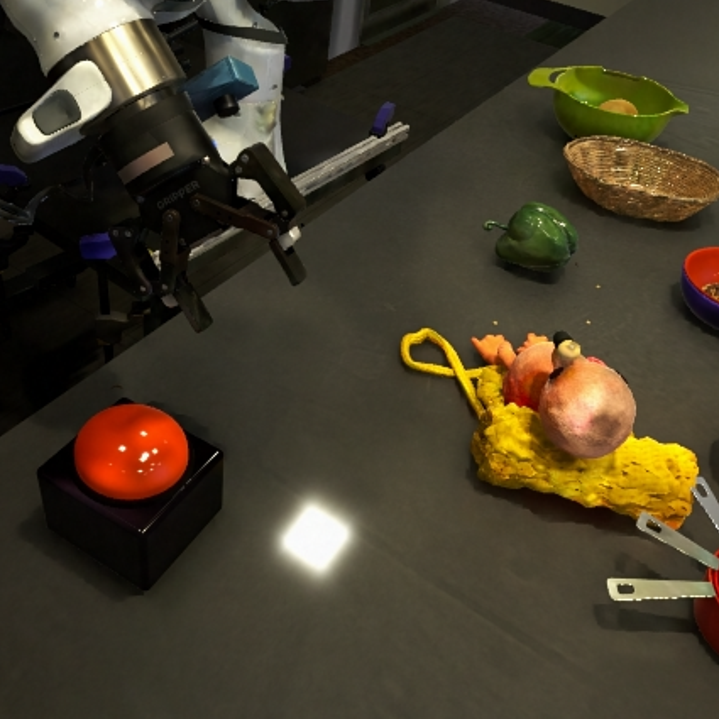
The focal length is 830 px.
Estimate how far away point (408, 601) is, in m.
0.651
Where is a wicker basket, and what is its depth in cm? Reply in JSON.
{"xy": [635, 171], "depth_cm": 123.6}
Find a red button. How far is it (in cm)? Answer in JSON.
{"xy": [144, 474], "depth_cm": 59.7}
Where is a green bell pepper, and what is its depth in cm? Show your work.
Position in the image: (533, 237)
Edges: (497, 257), (571, 223)
Span in the image = √((571 - 497)² + (257 - 223)²) = 81 px
True span ≈ 9.6 cm
Distance = focal length × true span / span in the image = 830 × 9.6 / 81 = 98.4 cm
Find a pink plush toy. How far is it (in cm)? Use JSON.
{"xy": [582, 398], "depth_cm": 66.6}
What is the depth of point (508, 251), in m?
1.010
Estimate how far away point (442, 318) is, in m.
0.940
